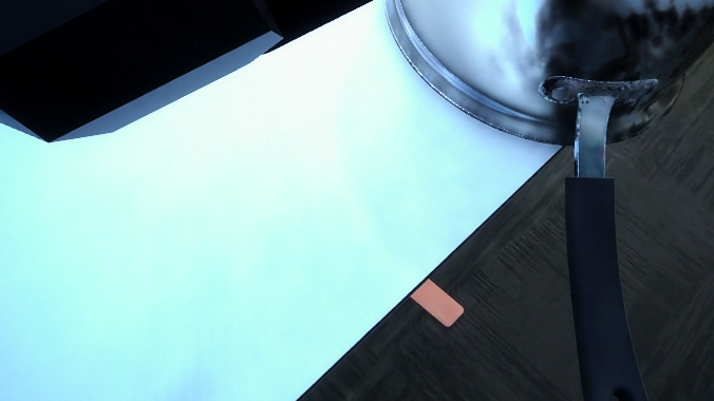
What depth does the camera see the silver pot @ (556,18) at?
Roughly 0.203 meters
Find the depth of the point at (468,261).
Roughly 0.901 meters
Which one is closer to the lens, the point at (323,312) or the point at (435,331), in this image?
The point at (323,312)
What is the distance between the camera and the point at (438,53)?
Roughly 0.256 meters
Does the point at (356,280) appear deeper in the image than the point at (489,96)?
No
Compute the depth of the point at (109,280) in camera coordinates.
Roughly 0.202 meters
How far is the point at (468,261) to the point at (323,312)?
Roughly 0.728 meters
